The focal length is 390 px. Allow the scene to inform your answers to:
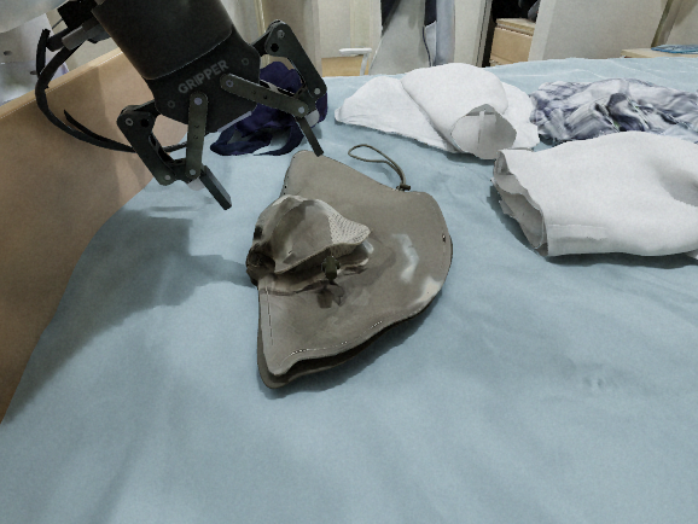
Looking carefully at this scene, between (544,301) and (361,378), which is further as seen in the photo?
(544,301)

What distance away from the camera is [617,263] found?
386mm

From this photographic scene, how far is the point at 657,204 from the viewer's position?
0.403 metres

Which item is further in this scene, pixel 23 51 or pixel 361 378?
pixel 23 51

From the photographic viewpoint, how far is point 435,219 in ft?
1.346

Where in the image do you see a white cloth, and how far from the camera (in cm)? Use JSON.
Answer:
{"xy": [396, 106], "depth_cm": 69.6}

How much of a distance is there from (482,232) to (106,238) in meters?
0.388

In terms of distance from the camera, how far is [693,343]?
12.08 inches

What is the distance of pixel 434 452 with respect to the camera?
0.238 metres

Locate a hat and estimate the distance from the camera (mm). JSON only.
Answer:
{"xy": [347, 266], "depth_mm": 349}

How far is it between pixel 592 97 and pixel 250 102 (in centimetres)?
65.5

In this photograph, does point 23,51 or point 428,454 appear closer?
point 428,454

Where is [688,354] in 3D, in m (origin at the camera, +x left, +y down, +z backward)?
(-0.257, 0.068, -0.299)

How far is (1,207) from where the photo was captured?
0.825ft

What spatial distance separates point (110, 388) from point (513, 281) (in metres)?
0.320

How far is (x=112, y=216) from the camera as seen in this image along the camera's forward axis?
0.392 meters

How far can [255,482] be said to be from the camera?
8.56 inches

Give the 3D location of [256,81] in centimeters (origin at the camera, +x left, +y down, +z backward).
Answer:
(6.9, -13.5, -27.9)

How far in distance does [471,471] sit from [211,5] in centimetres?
32.1
